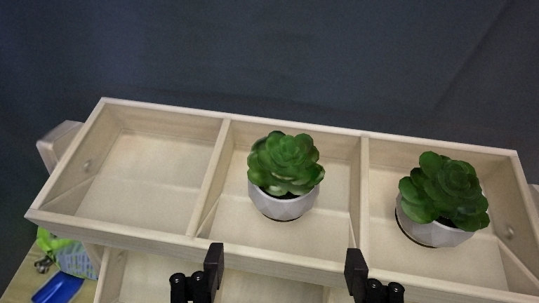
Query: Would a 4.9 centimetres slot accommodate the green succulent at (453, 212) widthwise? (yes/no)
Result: no
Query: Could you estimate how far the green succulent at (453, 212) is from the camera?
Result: Roughly 21.8 centimetres from the viewpoint.
